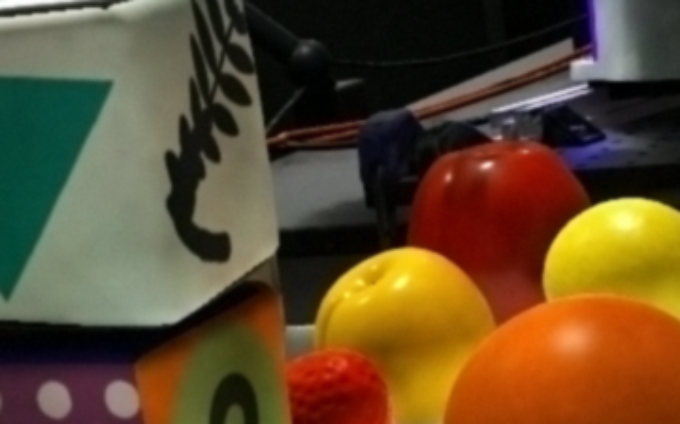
The printed cube at pixel (57, 212) sits 41.6 centimeters from the camera.
As the crow flies, the spot at pixel (215, 343) to the printed cube at pixel (57, 212) is 5.5 centimeters.
The distance between the camera and the spot at pixel (615, 51) comes out to 101.7 centimeters.
